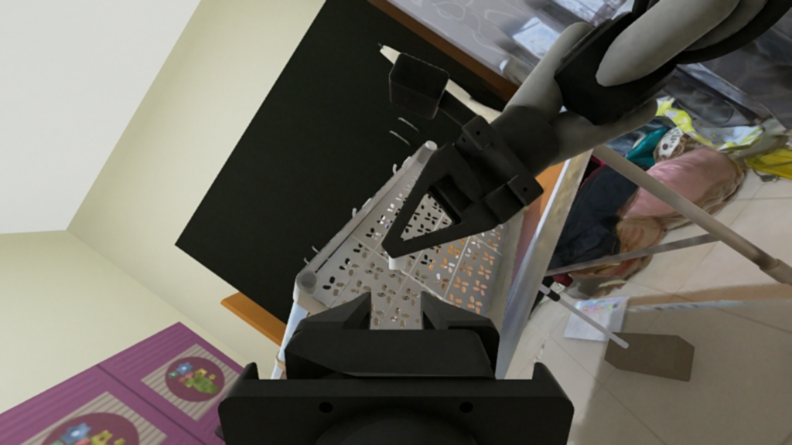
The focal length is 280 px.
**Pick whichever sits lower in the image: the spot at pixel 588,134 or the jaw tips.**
The jaw tips are lower in the image.

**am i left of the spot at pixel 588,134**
yes

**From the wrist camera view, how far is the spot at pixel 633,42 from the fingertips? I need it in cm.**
Measured at the fingertips, my distance to the spot at pixel 633,42 is 20.6 centimeters.

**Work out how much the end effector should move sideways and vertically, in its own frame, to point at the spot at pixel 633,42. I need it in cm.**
The sideways and vertical offset from the gripper's axis to the spot at pixel 633,42 is 13.4 centimeters to the right and 15.5 centimeters up.

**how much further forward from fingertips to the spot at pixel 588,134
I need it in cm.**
To be level with the spot at pixel 588,134, the gripper must still advance 4.4 centimeters.

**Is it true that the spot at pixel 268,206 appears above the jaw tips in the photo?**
Yes.

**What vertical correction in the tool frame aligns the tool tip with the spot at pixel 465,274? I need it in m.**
In the tool frame, the vertical correction needed to align with the spot at pixel 465,274 is 0.060 meters down.

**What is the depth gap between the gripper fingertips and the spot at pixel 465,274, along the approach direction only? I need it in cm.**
Only counting the approach direction, the spot at pixel 465,274 is forward of the fingertip plane by 15.6 centimeters.

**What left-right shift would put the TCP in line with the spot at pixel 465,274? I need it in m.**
In the left-right direction, the spot at pixel 465,274 is displaced from the claw by 0.087 meters to the right.

